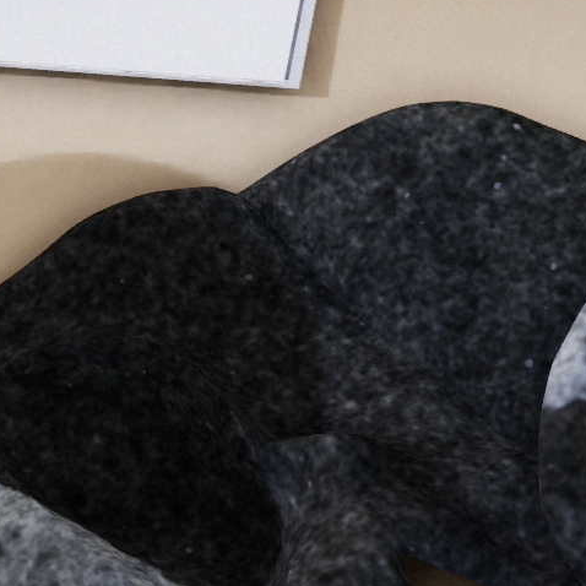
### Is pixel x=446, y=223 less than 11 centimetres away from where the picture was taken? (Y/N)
N

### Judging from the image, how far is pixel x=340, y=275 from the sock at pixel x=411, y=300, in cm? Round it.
Close to 1 centimetre.

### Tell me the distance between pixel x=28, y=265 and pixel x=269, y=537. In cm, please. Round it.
roughly 5 centimetres

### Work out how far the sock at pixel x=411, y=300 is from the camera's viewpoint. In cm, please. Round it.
Maybe 18 centimetres.

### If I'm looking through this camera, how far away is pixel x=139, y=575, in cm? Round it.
I'd estimate 16 centimetres.

